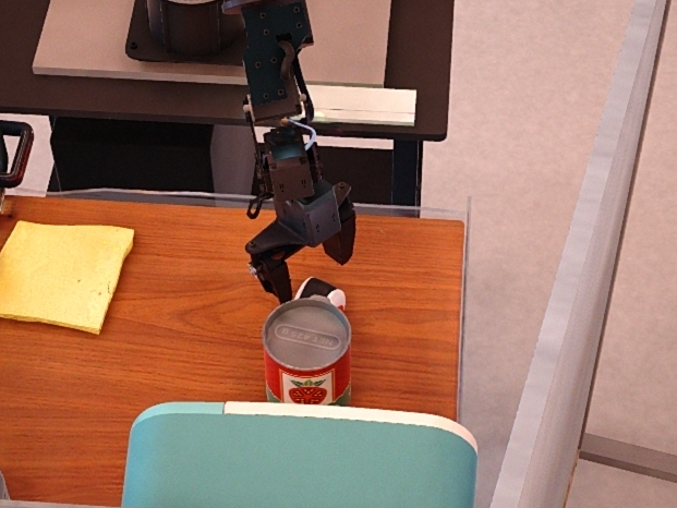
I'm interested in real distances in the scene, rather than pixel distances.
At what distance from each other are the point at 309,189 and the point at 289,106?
0.064 metres

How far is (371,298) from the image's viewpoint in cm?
131.3

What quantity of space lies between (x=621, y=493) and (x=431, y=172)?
577 mm

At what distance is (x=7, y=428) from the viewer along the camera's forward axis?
4.064 ft

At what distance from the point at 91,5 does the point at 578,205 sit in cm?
60.5

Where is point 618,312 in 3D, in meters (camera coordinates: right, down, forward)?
(0.379, 0.079, 2.194)

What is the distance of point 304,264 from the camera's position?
4.382 feet

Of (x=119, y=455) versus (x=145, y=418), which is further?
(x=119, y=455)

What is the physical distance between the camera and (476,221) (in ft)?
7.532

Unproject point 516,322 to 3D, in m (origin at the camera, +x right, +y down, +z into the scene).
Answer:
(0.239, 0.092, 2.185)

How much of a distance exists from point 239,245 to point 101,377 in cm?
16.7

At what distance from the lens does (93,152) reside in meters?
1.706

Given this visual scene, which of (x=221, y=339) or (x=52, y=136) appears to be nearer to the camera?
(x=221, y=339)

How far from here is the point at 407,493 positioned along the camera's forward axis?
3.366 feet

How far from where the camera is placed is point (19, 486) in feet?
3.959

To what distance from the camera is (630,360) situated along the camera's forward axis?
214.5 centimetres

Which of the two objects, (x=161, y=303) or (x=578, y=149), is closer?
(x=161, y=303)
